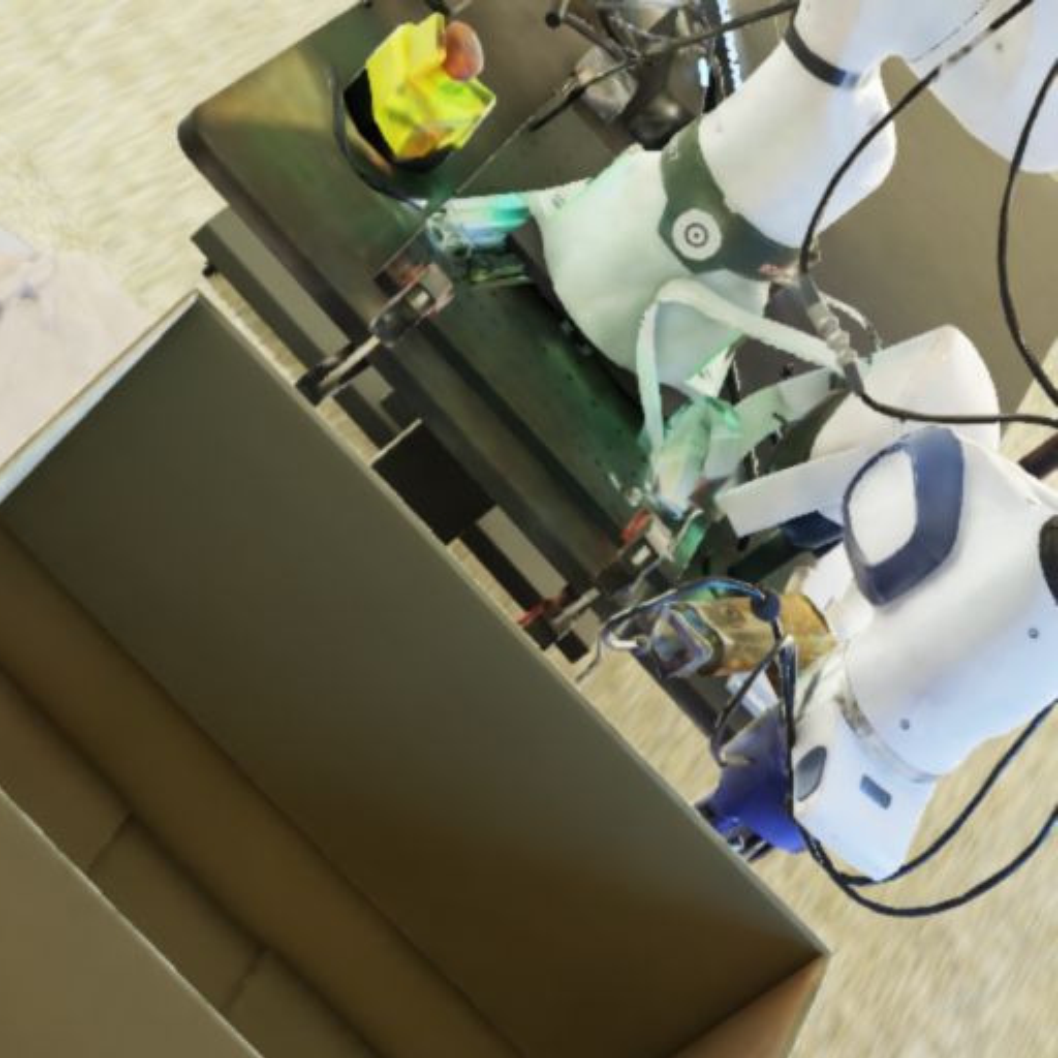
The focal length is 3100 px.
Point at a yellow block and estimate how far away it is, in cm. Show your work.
Location: (393, 106)
Edges: (371, 146), (478, 39)
Size in pixels = √((478 − 371)² + (146 − 39)²) = 151 px
True size ≈ 10.4 cm
Depth = focal length × true size ÷ size in pixels = 3100 × 10.4 ÷ 151 = 213.5 cm
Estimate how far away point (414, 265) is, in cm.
209.7
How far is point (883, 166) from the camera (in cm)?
205.9
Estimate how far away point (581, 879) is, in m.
1.56
